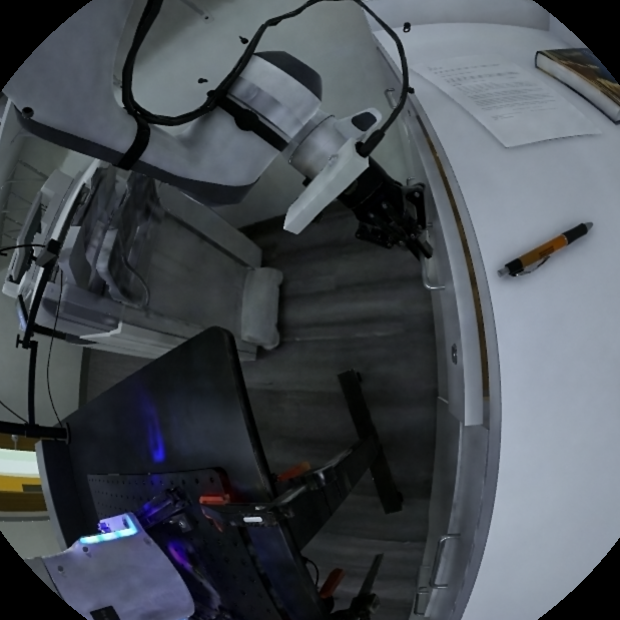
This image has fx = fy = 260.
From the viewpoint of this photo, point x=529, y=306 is 6.6 inches away.
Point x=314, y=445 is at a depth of 40.9 inches.
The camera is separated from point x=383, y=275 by 44.5 inches.
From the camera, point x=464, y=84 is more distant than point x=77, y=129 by 6.5 inches.
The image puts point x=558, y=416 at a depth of 5.2 inches.
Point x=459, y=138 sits 9.2 inches from the camera.
